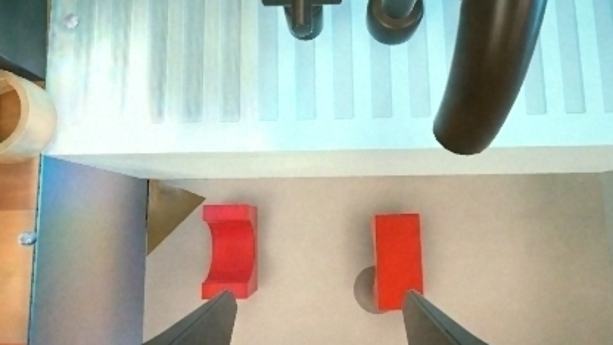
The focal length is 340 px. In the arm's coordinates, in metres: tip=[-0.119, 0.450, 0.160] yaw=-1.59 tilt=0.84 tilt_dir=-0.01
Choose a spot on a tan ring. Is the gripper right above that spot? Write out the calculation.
Tan ring: at (43, 124)
Where the gripper would land: (326, 258)
Offset right in the picture ≈ -0.127 m
Offset up in the picture ≈ 0.071 m
Picture right, in the arm's axes = (cos(yaw), sin(yaw)) = (cos(-1.59), sin(-1.59)) = (-0.019, -1.000)
Picture up, in the arm's axes = (-sin(yaw), cos(yaw)) = (1.000, -0.019)
Move = offset right × picture right + offset up × picture up = -0.127 × (-0.019, -1.000) + 0.071 × (1.000, -0.019) = (0.073, 0.126) m
Goal = tip + move = (-0.119, 0.450) + (0.073, 0.126) = (-0.046, 0.576) m
Length of the move = √(0.073² + 0.126²) = 0.146 m
Lined up (within 0.02 m)? 0.146 ≥ 0.02, so no
